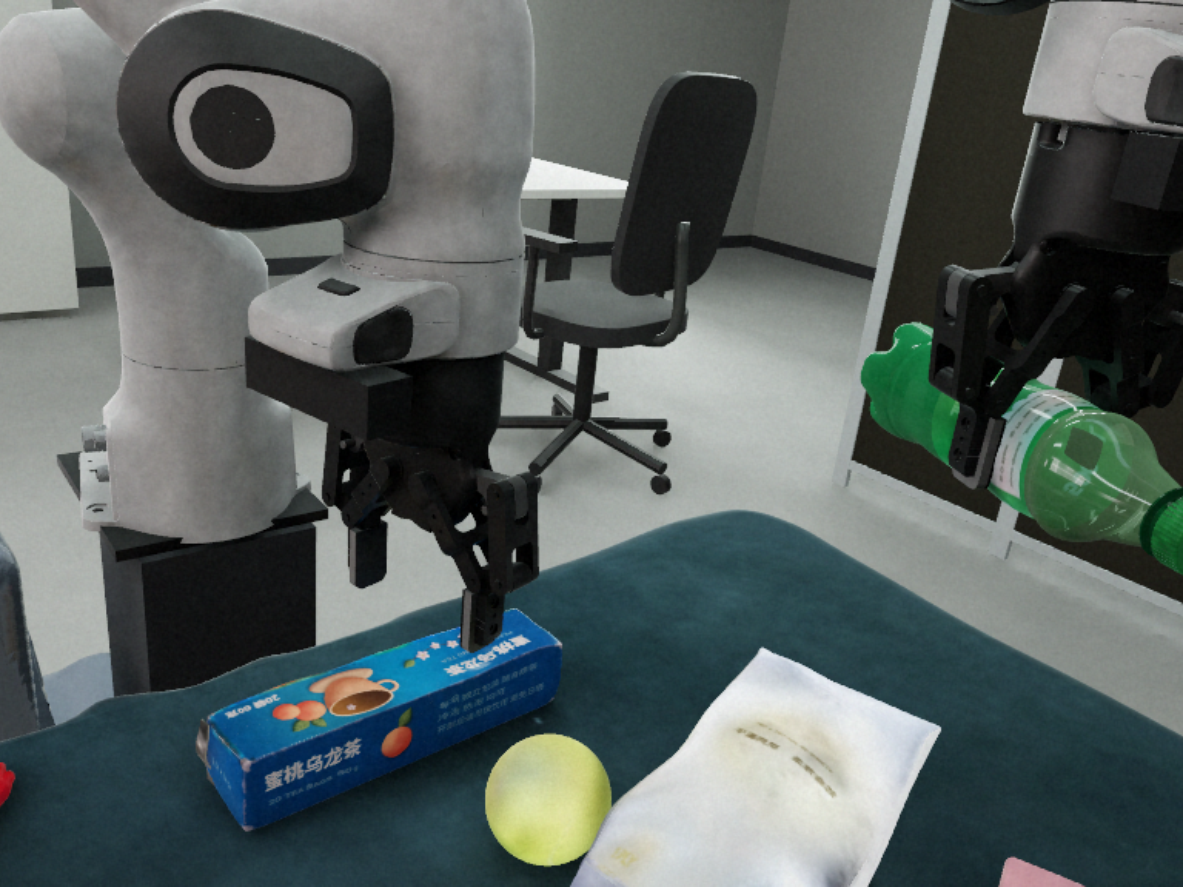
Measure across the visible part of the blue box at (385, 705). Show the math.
Real span ≈ 21.4 cm
Endpoints: (211, 781), (552, 634)
Span in pixels = √((552 - 211)² + (781 - 634)²) = 371 px
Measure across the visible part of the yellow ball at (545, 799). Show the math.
Real span ≈ 6.4 cm
Endpoints: (516, 857), (576, 740)
Span in pixels = √((576 - 516)² + (857 - 740)²) = 131 px
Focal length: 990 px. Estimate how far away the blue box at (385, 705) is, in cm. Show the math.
Distance from the camera = focal length × real span / span in pixels = 990 × 21.4 / 371 = 57.1 cm
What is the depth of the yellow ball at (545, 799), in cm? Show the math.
Distance from the camera = focal length × real span / span in pixels = 990 × 6.4 / 131 = 48.4 cm
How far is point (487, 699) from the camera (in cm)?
60.8
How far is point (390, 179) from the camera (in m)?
0.43
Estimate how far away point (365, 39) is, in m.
0.41
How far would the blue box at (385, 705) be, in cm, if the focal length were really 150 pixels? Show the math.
Distance from the camera = focal length × real span / span in pixels = 150 × 21.4 / 371 = 8.7 cm
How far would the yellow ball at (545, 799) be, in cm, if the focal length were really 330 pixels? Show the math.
Distance from the camera = focal length × real span / span in pixels = 330 × 6.4 / 131 = 16.1 cm
